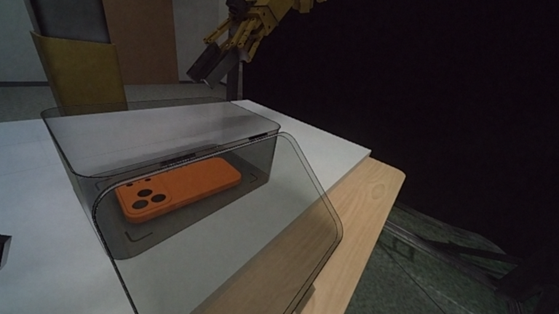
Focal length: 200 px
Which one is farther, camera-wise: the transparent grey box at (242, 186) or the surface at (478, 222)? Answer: Farther: the surface at (478, 222)
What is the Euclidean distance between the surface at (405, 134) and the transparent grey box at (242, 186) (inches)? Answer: approx 48.1 inches
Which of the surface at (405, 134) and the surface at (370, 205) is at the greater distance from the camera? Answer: I think the surface at (405, 134).
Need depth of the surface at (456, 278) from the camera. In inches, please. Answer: The depth is 38.3 inches.
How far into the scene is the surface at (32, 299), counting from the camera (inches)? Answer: Roughly 6.0 inches.
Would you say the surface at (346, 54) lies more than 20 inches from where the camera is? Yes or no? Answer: Yes
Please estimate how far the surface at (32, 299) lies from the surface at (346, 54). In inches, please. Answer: Around 56.2 inches.
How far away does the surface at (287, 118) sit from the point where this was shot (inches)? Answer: Its depth is about 26.3 inches.
